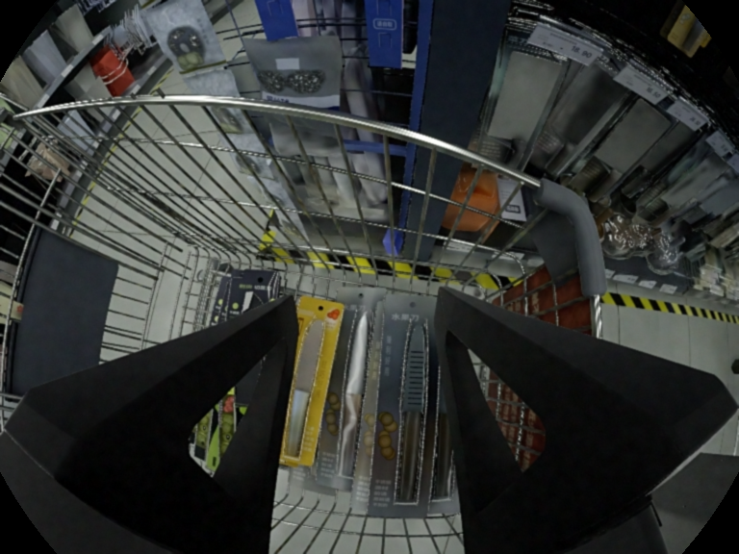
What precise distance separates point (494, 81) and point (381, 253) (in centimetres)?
64.8

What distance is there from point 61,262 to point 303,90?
425 millimetres

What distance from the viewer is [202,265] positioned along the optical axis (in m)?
0.955

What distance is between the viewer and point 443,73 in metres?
0.299

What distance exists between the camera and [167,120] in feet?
4.202

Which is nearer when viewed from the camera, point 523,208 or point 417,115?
point 417,115

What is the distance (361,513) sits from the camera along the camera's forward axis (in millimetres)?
679

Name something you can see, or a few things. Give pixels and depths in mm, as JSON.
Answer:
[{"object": "grey knife packet", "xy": [344, 386], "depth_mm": 360}]

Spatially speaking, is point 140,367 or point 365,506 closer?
point 140,367

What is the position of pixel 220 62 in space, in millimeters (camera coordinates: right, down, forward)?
(-208, -300, 286)

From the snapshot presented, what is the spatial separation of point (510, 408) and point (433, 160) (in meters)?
0.268

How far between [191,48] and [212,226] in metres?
0.852

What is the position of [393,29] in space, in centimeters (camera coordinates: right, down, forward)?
(2.7, -28.6, 24.5)

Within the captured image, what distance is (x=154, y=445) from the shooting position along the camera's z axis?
24 mm

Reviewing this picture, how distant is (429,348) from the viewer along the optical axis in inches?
13.73

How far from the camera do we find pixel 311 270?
92.9 cm

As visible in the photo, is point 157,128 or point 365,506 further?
point 157,128

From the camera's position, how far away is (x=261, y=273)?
16.78 inches
